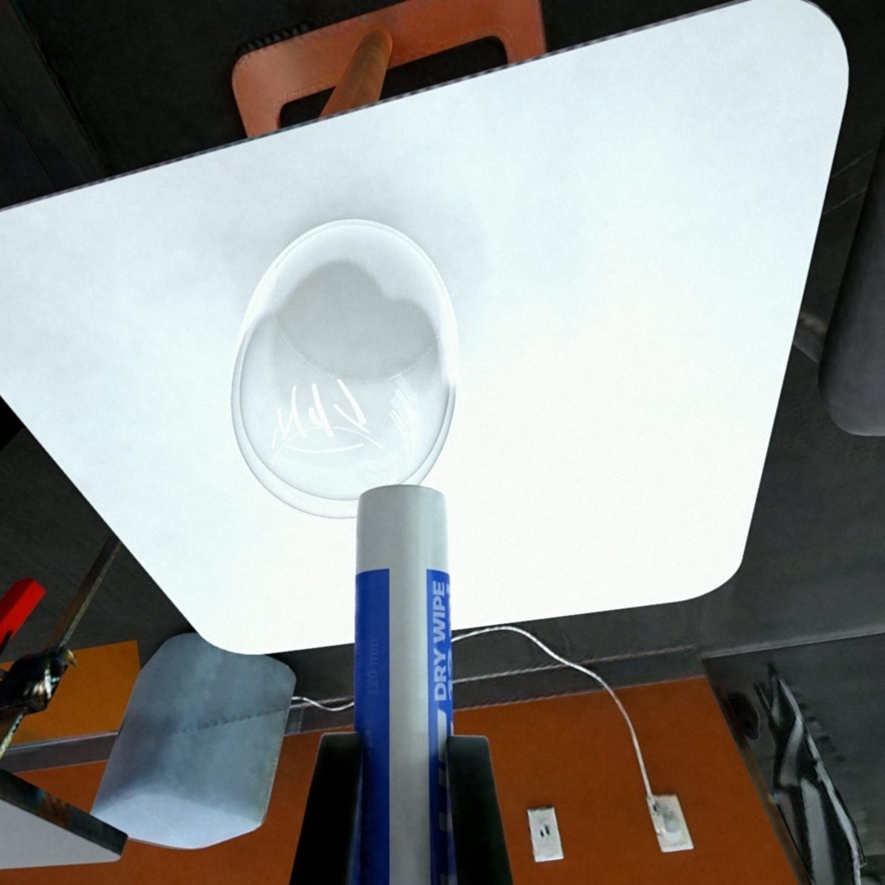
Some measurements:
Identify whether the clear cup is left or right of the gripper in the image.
left
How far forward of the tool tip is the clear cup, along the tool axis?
~3 inches
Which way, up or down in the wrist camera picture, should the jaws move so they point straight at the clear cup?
up
